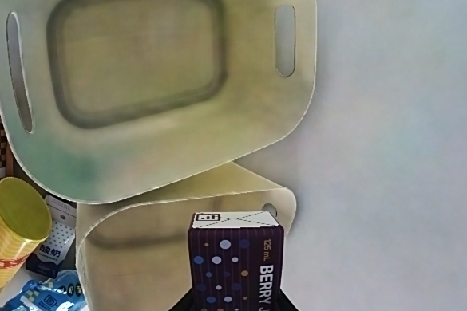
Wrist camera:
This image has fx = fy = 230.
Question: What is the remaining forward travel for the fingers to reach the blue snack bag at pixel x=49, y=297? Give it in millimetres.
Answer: 17 millimetres.

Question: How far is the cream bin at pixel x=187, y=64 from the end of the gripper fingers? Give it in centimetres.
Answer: 25.6 centimetres.

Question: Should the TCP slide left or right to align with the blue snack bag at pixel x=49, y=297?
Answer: Left.

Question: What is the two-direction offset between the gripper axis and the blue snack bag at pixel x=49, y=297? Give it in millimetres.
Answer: Left by 218 millimetres, down by 69 millimetres.

